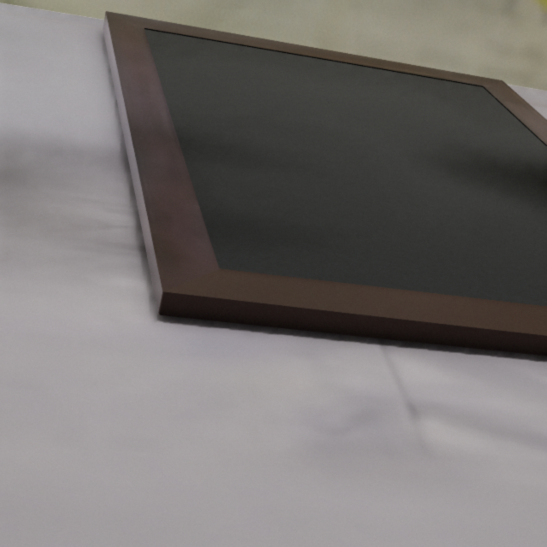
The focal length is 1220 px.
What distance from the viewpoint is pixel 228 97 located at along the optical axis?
0.71 metres

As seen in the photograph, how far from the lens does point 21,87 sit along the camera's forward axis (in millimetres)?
687

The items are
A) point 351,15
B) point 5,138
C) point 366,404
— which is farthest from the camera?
point 351,15

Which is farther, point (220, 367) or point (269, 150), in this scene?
point (269, 150)

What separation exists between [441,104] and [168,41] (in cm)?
18.1

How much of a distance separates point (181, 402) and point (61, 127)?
262 mm

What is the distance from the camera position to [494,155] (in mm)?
721

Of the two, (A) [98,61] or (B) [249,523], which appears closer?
(B) [249,523]

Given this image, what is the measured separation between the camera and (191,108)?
0.68 metres

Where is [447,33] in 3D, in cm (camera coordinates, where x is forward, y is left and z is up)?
(94.9, -13.5, 18.6)

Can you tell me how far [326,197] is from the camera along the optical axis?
1.963 feet

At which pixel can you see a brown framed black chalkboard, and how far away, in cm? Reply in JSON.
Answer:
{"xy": [430, 255], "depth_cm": 56.1}

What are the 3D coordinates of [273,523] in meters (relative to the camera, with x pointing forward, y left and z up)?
(0.374, 0.000, -0.076)

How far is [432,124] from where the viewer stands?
75.0 cm

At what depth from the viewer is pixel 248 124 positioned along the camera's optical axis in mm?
674

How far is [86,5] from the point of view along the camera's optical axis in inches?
36.03

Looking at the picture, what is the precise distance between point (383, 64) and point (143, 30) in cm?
17.1

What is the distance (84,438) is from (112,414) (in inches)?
0.70
